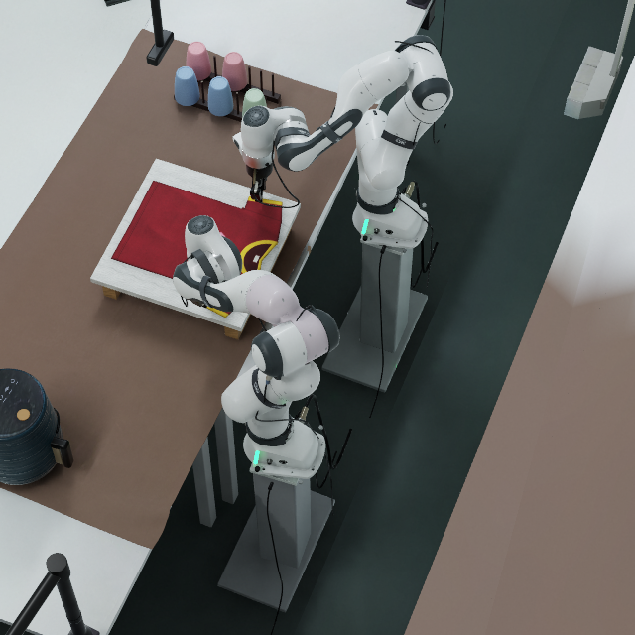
Query: Please report the distance between the lens and the board at <125, 280>. Report lengths in m.
Result: 4.42 m
Query: Where along the depth axis is the spot at pixel <154, 518>, counting from the camera? Report lengths in m.
Result: 4.14 m
Query: Hey, which is nearer the camera, the blue cup at <225, 101> or the spot at pixel <454, 180>?
Result: the blue cup at <225, 101>
Query: Camera-to-spot at pixel <311, 420> range? Report lengths in m.
Result: 5.16 m
Query: From this vantage point, how far off is the spot at pixel <319, 358>? Report lengths in m.
Result: 5.28 m
Query: The board at <125, 280> from the blue cup at <225, 101>, distance? Report lengths in m.
Result: 0.71 m
Query: Depth to the spot at pixel <44, 615>, please. Report lengths in m.
Result: 4.01 m
Query: Distance from the spot at pixel <88, 378> to the spot at pixel <311, 420>? Report lengths in m.
Result: 1.01 m
